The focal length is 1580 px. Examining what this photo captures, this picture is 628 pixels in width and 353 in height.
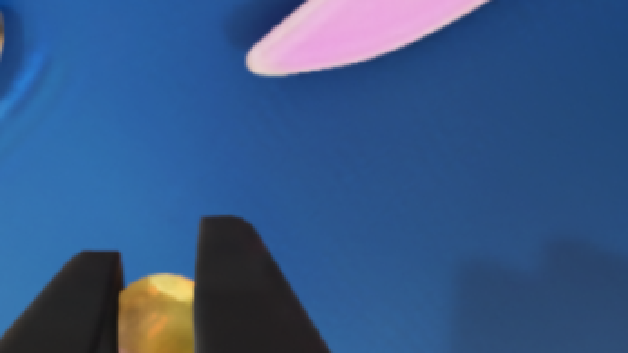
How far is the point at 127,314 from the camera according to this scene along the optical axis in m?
0.099

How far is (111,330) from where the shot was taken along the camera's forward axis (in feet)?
0.306

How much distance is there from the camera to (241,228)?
97 mm

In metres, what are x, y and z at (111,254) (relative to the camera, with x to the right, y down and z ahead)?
(-0.013, 0.005, 0.100)

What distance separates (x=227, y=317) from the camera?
8.1cm

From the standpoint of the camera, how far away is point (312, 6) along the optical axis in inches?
5.60

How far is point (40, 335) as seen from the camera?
8.6 centimetres

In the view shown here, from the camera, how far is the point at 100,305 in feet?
0.297

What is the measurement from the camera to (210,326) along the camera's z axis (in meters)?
0.080

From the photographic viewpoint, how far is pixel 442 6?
143 millimetres

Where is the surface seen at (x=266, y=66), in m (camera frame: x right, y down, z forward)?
(-0.004, -0.010, 0.145)

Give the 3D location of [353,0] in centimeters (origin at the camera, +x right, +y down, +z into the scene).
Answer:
(0.4, -1.6, 14.2)
